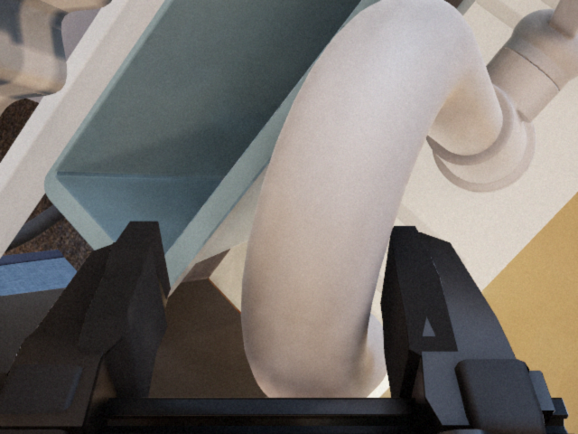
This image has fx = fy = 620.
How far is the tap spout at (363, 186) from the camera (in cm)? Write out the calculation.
Physical span ≈ 8.9 cm
Opposite edges: (266, 394), (449, 4)
Apparent span = sqrt((449 - 266)^2 + (394 - 4)^2) = 431 px
Distance from the camera = focal length * physical span / apparent span = 620 * 8.9 / 431 = 12.8 cm
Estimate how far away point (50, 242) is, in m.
1.101
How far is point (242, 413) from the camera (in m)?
0.103
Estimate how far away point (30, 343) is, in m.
0.104
